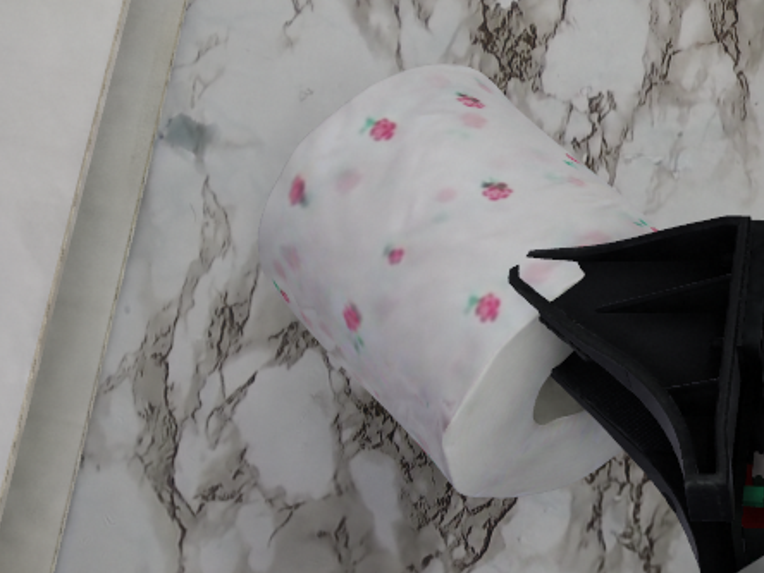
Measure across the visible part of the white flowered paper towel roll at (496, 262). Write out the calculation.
Real size ≈ 10.5 cm
Endpoints: (363, 386), (593, 173)
Size in the image = √((593 - 363)² + (386 - 173)²) = 313 px
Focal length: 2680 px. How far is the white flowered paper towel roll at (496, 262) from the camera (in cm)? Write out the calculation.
Distance = focal length · real size / size in the image = 2680 · 10.5 / 313 = 89.9 cm
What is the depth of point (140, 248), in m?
1.062
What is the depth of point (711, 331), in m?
0.829
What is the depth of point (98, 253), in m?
0.991
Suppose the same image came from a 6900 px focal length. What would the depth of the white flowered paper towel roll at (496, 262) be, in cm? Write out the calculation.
Distance = focal length · real size / size in the image = 6900 · 10.5 / 313 = 231.5 cm
